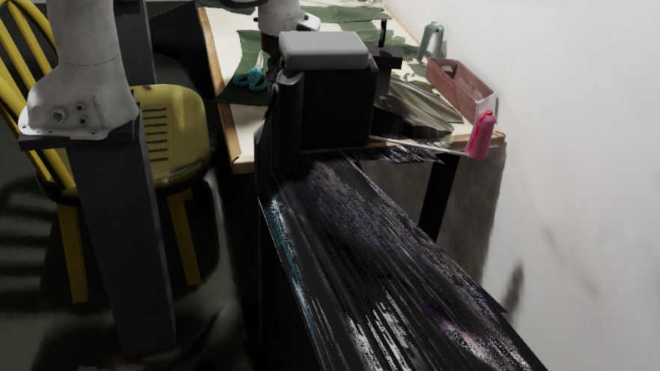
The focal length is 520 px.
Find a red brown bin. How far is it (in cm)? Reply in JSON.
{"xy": [448, 76], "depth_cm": 126.6}
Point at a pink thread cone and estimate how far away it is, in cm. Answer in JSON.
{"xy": [481, 129], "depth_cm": 102.3}
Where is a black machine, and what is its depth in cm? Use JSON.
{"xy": [328, 85], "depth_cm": 99.2}
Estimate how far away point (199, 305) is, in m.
1.645
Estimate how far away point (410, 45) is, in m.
1.507
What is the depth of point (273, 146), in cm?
99.9
